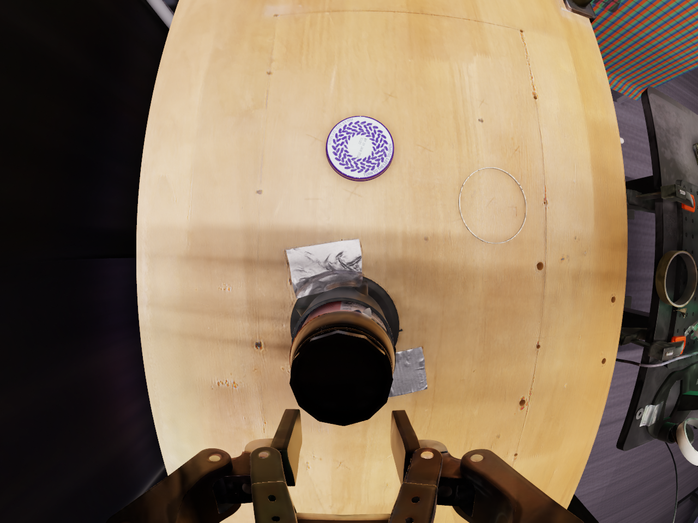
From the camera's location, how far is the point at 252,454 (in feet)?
0.339

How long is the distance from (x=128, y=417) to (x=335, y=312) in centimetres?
67.6

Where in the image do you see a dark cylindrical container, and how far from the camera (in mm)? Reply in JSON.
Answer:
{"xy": [336, 382], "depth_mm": 183}

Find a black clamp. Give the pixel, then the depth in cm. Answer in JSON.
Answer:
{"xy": [648, 202], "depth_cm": 35.9}

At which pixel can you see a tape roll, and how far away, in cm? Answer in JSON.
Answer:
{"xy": [661, 282], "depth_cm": 30.8}

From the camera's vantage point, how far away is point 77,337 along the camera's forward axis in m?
0.397

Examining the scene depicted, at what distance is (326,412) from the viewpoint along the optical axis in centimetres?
18.3

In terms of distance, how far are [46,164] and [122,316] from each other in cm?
33.3

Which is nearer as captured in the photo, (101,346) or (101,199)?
(101,346)

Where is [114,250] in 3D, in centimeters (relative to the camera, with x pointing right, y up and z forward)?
(-53.7, 2.4, 60.2)

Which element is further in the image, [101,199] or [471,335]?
[101,199]

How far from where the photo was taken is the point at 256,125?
302mm

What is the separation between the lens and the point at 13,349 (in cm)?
25.7

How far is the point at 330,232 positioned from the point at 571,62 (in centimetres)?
38.9

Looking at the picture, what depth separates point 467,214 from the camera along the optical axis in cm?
30.5

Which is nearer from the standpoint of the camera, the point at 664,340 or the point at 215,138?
the point at 215,138

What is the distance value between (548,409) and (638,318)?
74.5cm

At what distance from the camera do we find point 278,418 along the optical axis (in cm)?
31.4

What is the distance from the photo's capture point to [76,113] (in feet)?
1.253

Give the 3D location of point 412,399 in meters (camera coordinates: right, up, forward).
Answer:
(0.066, -0.145, 0.312)
